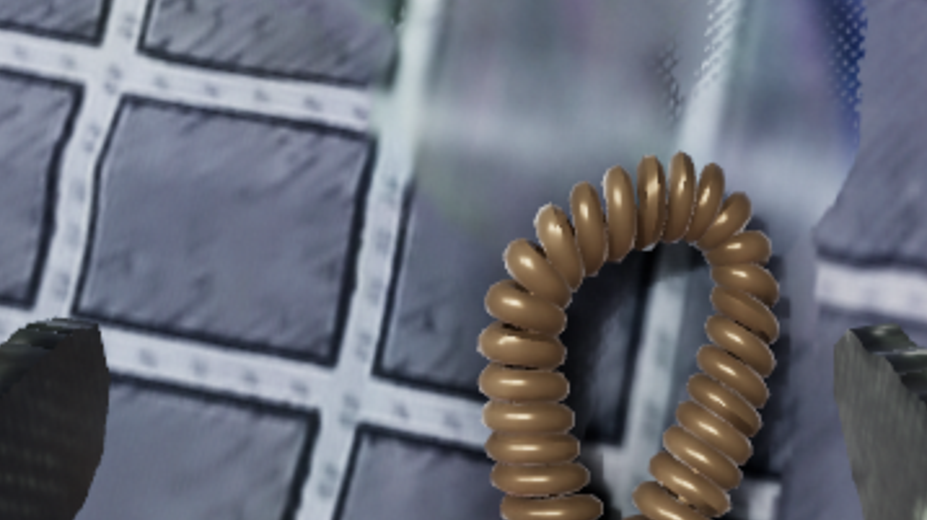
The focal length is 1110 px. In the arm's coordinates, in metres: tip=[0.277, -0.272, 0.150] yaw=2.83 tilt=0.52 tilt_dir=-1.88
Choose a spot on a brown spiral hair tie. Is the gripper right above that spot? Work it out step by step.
Brown spiral hair tie: at (703, 221)
Where the gripper would land: (479, 379)
Offset right in the picture ≈ 0.028 m
Offset up in the picture ≈ 0.020 m
Picture right, in the arm's axes = (cos(yaw), sin(yaw)) = (cos(2.83), sin(2.83)) = (-0.952, 0.307)
Picture up, in the arm's axes = (-sin(yaw), cos(yaw)) = (-0.307, -0.952)
Move = offset right * picture right + offset up * picture up = 0.028 * (-0.952, 0.307) + 0.020 * (-0.307, -0.952) = (-0.033, -0.010) m
Target = tip + move = (0.277, -0.272) + (-0.033, -0.010) = (0.244, -0.282) m
Length of the move = sqrt((-0.033)^2 + (-0.010)^2) = 0.034 m
Lined up (within 0.02 m)? 0.034 >= 0.02, so no
